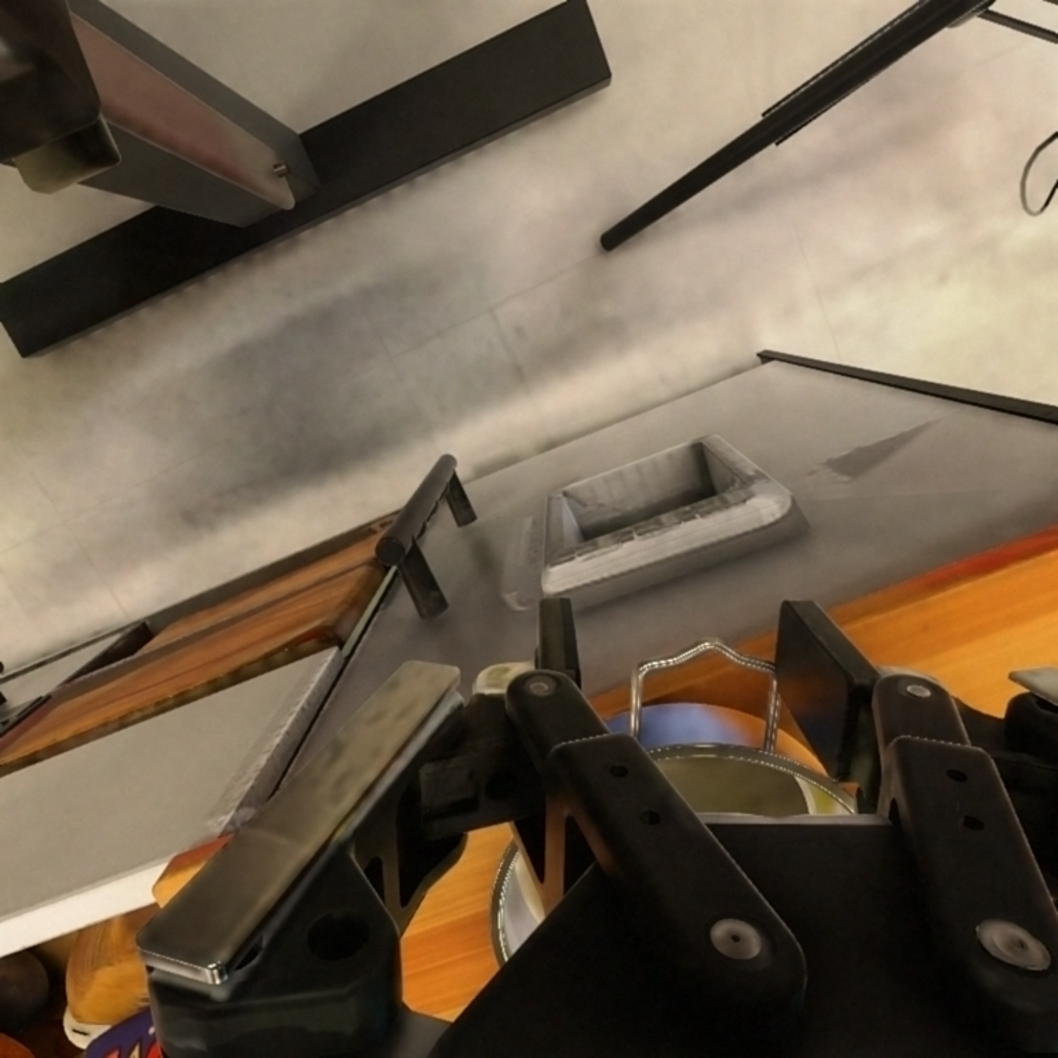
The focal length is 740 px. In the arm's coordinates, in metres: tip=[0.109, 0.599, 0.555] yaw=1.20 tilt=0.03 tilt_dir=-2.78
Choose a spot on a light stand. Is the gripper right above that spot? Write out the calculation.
Light stand: at (929, 11)
Going straight down, the gripper lands at: (577, 380)
Offset right in the picture ≈ 0.183 m
Offset up in the picture ≈ 0.230 m
Picture right, in the arm's axes = (cos(yaw), sin(yaw)) = (cos(1.20), sin(1.20)) = (0.362, 0.932)
Picture up, in the arm's axes = (-sin(yaw), cos(yaw)) = (-0.932, 0.362)
Move = offset right · picture right + offset up · picture up = 0.183 · (0.362, 0.932) + 0.230 · (-0.932, 0.362) = (-0.148, 0.254) m
New position = tip + move = (0.109, 0.599) + (-0.148, 0.254) = (-0.039, 0.853) m
Length of the move = √((-0.148)² + 0.254²) = 0.294 m
Lined up (within 0.02 m)? 0.294 ≥ 0.02, so no
